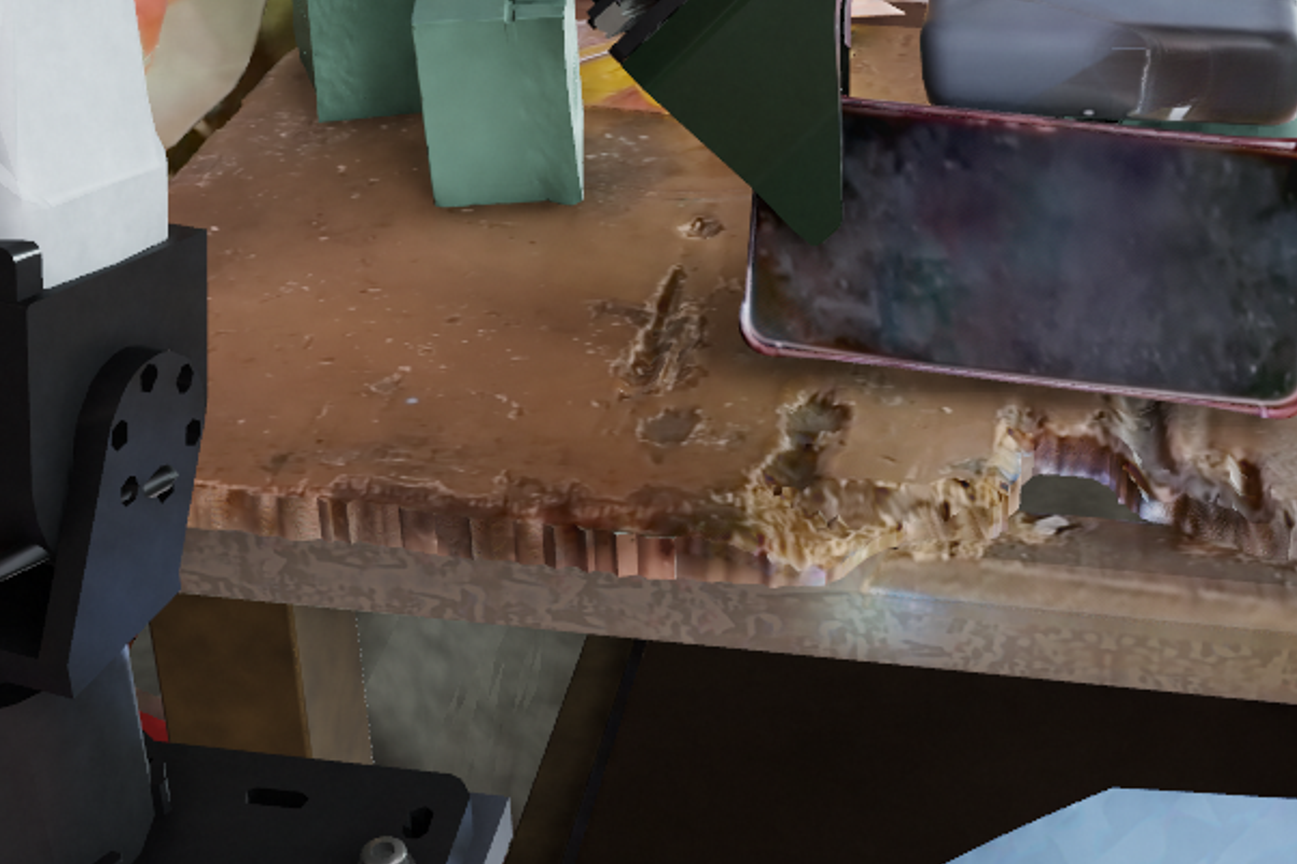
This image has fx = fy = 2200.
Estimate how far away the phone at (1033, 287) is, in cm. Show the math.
Physical size: about 8.2 cm
Endpoints: (1022, 383), (1055, 117)
Size in pixels = sqrt((1055 - 1022)^2 + (383 - 117)^2) = 268 px
Depth = focal length * physical size / size in pixels = 2200 * 8.2 / 268 = 67.3 cm
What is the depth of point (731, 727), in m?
1.223
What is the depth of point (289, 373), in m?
0.700
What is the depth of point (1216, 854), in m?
0.892
